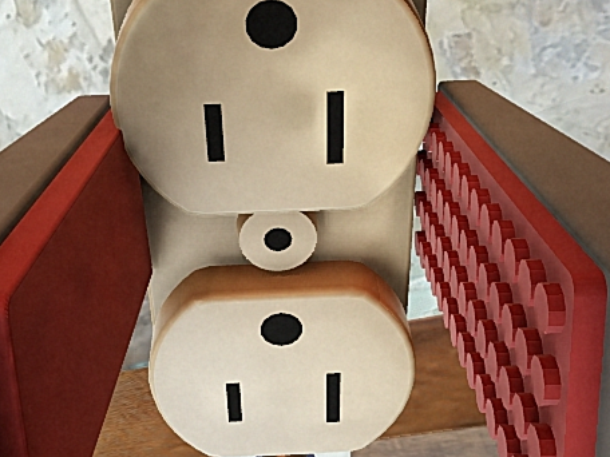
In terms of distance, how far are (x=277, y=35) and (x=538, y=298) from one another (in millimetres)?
42

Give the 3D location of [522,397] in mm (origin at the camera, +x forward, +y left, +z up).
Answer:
(63, -15, -12)

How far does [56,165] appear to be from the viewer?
0.253ft

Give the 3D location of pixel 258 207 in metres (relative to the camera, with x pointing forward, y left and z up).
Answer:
(0.098, 0.005, 0.002)

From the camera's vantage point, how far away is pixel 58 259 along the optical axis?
0.064 meters

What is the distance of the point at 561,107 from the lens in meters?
0.305

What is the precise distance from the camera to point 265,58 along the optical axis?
88 millimetres

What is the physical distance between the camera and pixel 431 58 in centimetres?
9.0

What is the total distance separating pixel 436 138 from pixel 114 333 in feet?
0.124

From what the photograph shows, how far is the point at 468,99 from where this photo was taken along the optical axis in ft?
0.312

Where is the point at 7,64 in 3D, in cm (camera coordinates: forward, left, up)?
(29.4, 10.0, 5.5)

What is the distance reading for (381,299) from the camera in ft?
0.354

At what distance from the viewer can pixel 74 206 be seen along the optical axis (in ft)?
0.229

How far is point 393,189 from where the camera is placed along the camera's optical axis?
105 millimetres
